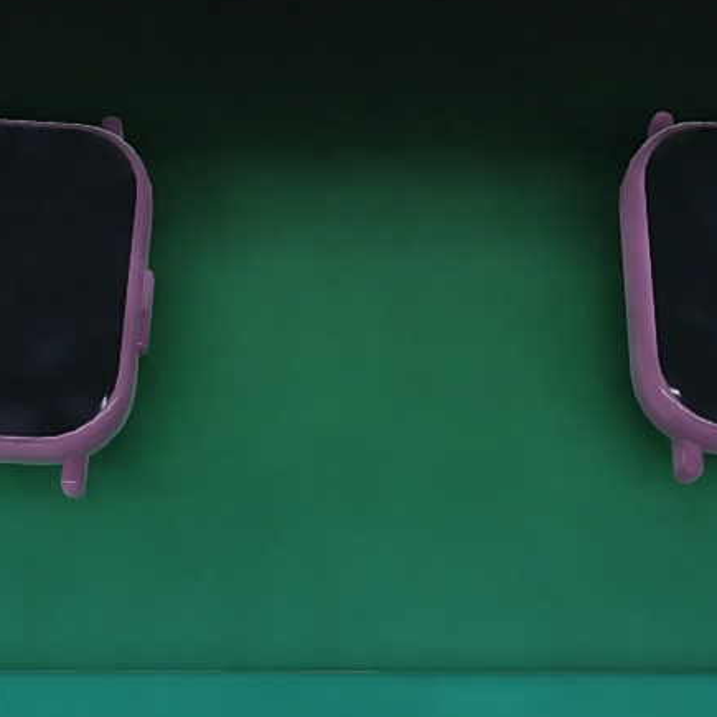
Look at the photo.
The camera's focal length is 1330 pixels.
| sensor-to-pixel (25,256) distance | 16.2 centimeters |
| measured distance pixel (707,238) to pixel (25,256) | 8.6 centimeters |
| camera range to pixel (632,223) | 17.3 centimeters |
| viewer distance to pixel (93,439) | 15.7 centimeters |
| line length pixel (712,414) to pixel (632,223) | 2.7 centimeters |
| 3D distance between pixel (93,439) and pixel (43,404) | 0.7 centimeters |
